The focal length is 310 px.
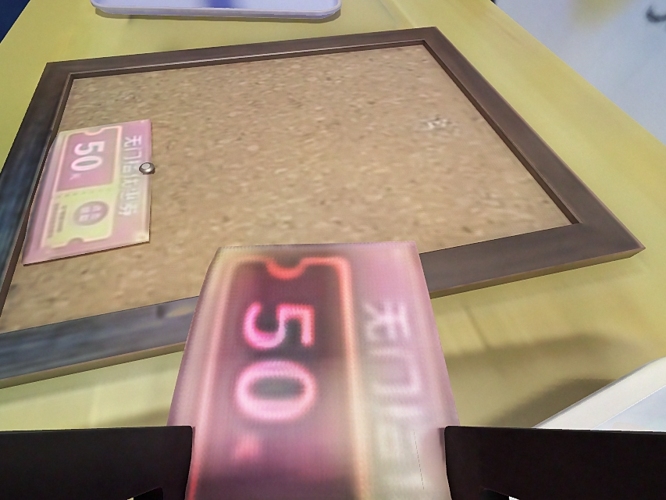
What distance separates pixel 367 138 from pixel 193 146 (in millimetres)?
139

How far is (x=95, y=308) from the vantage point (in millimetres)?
163

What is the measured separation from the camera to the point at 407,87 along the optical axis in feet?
0.98

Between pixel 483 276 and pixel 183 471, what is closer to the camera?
pixel 183 471

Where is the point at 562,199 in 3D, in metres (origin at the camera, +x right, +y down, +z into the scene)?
(0.156, -0.035, 0.228)

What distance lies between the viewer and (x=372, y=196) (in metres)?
0.22

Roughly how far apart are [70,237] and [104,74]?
19.3cm

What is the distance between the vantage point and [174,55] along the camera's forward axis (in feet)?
0.97

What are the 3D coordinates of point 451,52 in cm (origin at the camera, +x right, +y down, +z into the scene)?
(12.0, -20.2, 33.0)

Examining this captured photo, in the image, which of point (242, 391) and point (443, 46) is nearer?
point (242, 391)

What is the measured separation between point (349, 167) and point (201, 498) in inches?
8.30

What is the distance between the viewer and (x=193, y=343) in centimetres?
8.5

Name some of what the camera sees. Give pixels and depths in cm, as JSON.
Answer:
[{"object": "pink coupon", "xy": [73, 190], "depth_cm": 20.1}, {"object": "cork board", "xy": [281, 119], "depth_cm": 26.2}]

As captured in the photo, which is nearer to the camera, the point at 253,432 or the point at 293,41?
the point at 253,432

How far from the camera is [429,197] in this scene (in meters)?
0.23

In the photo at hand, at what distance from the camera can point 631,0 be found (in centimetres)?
32.9

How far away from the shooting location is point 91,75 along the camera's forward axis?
0.28 metres

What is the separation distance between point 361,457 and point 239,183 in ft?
0.62
